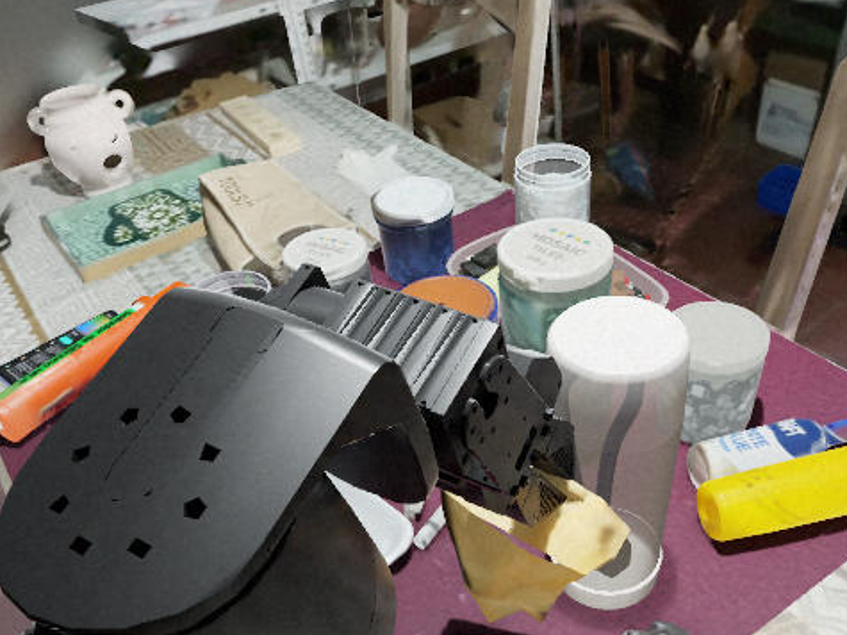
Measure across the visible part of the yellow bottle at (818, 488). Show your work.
Physical size ≈ 5.9 cm
Edge pixels: (810, 454), (825, 518)
Size in pixels = sqrt((825 - 810)^2 + (518 - 454)^2) = 66 px
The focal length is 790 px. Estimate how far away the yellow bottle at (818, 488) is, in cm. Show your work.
Distance = focal length * physical size / size in pixels = 790 * 5.9 / 66 = 70.6 cm
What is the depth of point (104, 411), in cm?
20.9
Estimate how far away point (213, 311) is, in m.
0.219
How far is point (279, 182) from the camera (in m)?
1.129
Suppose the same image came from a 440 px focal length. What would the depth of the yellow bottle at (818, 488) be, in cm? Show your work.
Distance = focal length * physical size / size in pixels = 440 * 5.9 / 66 = 39.3 cm
